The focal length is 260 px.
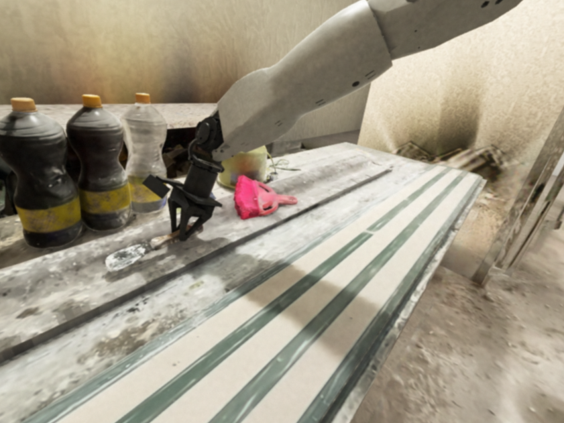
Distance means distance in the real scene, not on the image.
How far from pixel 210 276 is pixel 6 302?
308 mm

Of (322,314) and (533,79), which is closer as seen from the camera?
(322,314)

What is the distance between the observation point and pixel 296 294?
18.49 inches

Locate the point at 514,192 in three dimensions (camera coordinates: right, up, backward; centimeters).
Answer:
(126.6, 11.8, -156.4)

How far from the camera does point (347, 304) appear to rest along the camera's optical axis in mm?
473

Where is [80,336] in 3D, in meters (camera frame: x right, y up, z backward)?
(-0.289, -0.178, -0.363)

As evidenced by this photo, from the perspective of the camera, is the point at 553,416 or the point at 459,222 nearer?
the point at 459,222

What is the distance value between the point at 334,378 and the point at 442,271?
181.6cm

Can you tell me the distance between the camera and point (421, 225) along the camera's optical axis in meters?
0.765

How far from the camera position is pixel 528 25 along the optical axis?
1.317 metres

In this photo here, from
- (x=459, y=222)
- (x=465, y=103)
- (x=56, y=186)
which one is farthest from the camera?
(x=465, y=103)

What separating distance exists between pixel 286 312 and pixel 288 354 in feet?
0.225

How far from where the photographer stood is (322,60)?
1.131 ft

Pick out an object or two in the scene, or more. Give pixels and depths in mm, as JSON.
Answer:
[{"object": "long striped panel", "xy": [282, 316], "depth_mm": 425}, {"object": "small scraper", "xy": [125, 255], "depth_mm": 463}, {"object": "dark bottle", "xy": [105, 147], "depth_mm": 491}]

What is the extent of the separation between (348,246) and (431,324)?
114.7cm

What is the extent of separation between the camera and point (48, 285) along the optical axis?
0.405 meters

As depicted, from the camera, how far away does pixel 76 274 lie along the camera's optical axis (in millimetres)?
434

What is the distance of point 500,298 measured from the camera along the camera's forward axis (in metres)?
1.738
